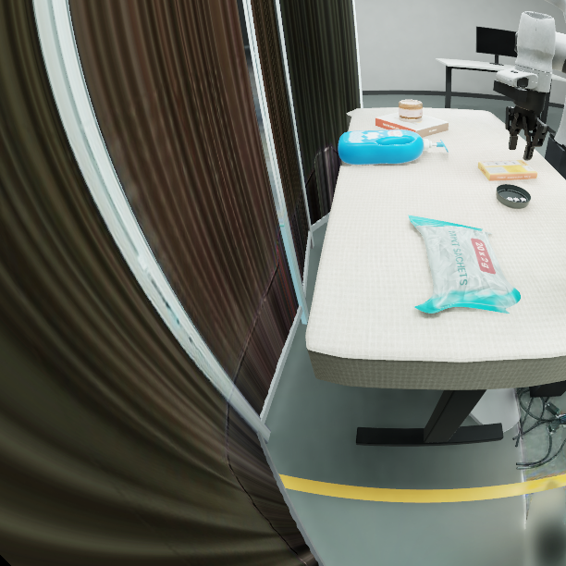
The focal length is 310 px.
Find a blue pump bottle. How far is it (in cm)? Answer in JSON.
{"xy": [394, 146], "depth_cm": 73.5}
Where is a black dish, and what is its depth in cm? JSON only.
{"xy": [502, 194], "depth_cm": 61.1}
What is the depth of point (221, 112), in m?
0.61
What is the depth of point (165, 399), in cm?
32.4
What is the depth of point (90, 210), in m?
0.30
